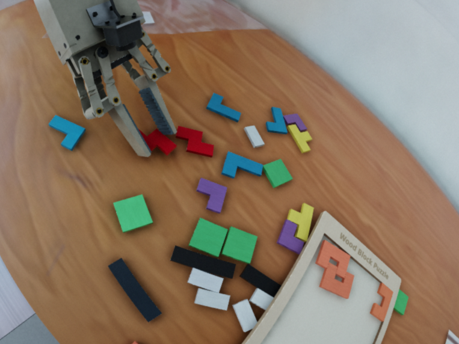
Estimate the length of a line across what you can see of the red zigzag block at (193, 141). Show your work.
Physical size: about 4.4 cm
Endpoints: (175, 137), (213, 146)
Size in the image = sqrt((213 - 175)^2 + (146 - 137)^2) = 39 px
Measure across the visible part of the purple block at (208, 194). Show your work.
Physical size: about 3.0 cm
Endpoints: (196, 190), (223, 200)
Size in the image = sqrt((223 - 196)^2 + (200 - 190)^2) = 29 px
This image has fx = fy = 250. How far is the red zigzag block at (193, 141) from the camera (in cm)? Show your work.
Depth = focal length * physical size / size in the image = 250 * 4.4 / 39 = 28.2 cm
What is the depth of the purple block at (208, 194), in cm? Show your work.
Depth = focal length * physical size / size in the image = 250 * 3.0 / 29 = 25.9 cm
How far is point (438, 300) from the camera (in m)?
0.233
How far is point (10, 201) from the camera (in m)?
0.177
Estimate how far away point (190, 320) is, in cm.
17.3
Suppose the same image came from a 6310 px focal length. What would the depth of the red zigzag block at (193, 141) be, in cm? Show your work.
Depth = focal length * physical size / size in the image = 6310 * 4.4 / 39 = 711.9 cm
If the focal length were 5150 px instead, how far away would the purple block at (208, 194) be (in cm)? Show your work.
Depth = focal length * physical size / size in the image = 5150 * 3.0 / 29 = 532.8 cm
